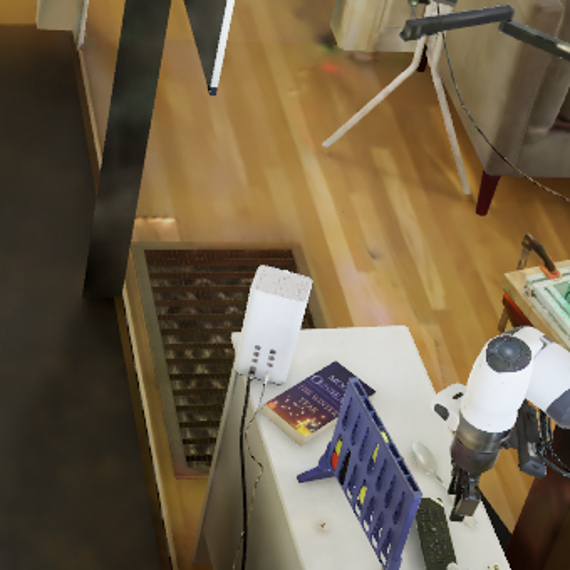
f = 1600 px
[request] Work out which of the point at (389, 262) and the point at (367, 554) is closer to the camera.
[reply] point at (367, 554)
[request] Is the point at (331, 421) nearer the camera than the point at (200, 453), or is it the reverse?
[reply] point at (331, 421)
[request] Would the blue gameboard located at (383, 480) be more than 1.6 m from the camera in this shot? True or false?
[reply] true
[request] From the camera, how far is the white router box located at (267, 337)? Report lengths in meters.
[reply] 2.9
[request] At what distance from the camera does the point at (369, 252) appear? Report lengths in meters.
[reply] 4.3
